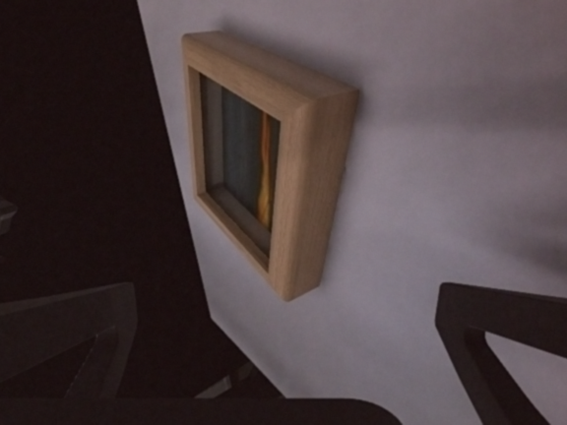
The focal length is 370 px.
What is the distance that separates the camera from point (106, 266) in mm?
1076

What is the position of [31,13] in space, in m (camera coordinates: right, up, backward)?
(-0.587, 0.464, -0.819)

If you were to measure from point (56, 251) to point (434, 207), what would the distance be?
108.5cm

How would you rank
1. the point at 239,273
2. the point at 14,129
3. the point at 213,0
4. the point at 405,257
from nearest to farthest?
the point at 405,257 → the point at 213,0 → the point at 239,273 → the point at 14,129

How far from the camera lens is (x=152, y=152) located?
1092 mm

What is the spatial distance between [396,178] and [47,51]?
3.318 feet

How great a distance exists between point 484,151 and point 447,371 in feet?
0.321

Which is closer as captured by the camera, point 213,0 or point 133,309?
point 133,309

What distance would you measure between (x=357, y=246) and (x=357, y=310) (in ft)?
0.131

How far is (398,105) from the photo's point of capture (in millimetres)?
144

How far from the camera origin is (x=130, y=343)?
102 mm

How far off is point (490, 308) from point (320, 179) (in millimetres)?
94

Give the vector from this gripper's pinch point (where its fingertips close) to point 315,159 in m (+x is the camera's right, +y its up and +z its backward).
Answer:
(0.013, 0.050, -0.050)

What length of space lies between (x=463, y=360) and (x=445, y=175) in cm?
6.5

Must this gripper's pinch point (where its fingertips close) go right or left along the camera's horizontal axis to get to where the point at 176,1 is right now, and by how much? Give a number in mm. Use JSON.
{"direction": "left", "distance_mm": 79}

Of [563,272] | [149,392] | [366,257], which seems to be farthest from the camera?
[149,392]

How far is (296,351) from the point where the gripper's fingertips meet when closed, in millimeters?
189

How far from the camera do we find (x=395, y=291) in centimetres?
17.7

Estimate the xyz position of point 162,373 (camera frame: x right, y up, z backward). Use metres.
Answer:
(-0.426, -0.566, -1.276)

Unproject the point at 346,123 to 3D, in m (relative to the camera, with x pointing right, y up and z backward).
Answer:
(0.027, 0.038, -0.160)

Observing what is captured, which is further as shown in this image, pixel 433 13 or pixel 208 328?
pixel 208 328

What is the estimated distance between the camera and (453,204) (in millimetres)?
139

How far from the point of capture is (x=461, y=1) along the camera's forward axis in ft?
0.379

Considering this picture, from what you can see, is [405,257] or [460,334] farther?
[405,257]

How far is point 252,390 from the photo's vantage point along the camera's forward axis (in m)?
1.283

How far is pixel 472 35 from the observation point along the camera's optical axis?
0.381 ft

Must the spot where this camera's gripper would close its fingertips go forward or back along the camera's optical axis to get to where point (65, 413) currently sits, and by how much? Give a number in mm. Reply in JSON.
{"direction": "back", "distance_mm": 84}
